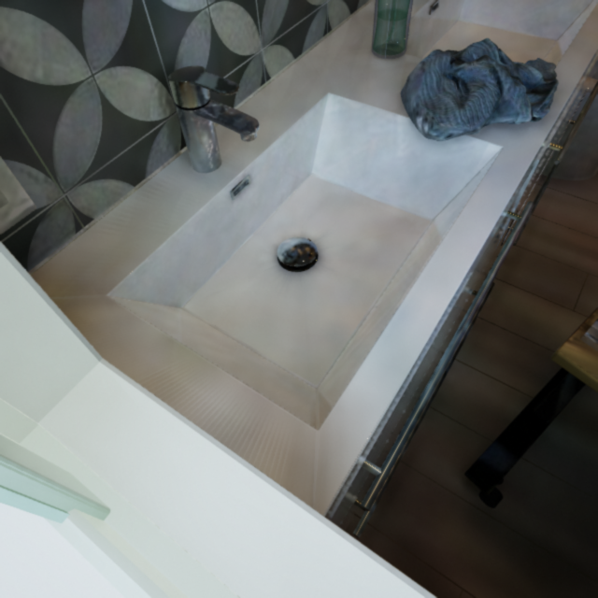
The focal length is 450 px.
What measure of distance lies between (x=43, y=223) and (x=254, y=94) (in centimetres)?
45.8

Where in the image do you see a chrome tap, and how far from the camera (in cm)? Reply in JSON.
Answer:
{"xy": [208, 149], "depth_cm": 68.7}

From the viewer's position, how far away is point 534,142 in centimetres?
72.1

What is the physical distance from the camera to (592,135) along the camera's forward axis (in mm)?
1753

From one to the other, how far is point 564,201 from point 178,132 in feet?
5.721

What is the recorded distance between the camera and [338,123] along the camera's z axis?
2.767ft

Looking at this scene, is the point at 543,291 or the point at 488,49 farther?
the point at 543,291

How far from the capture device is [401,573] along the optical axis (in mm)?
289

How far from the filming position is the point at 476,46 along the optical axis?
76.0 cm

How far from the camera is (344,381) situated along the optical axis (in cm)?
52.1

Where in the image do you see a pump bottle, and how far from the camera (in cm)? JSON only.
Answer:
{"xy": [387, 44], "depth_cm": 87.1}

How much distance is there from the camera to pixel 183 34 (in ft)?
2.158

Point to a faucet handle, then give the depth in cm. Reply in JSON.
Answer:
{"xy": [190, 85], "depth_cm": 60.0}

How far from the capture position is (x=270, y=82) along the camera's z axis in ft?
2.855

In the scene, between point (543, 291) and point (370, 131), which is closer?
point (370, 131)

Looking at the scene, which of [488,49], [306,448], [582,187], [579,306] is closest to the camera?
[306,448]

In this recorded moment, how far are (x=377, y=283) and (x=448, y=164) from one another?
0.244m

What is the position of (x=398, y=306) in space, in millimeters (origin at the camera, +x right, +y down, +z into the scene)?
(124, 9, 557)

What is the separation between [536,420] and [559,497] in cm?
21.2

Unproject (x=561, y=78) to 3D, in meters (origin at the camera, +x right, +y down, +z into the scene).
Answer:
(0.482, -0.405, 0.822)
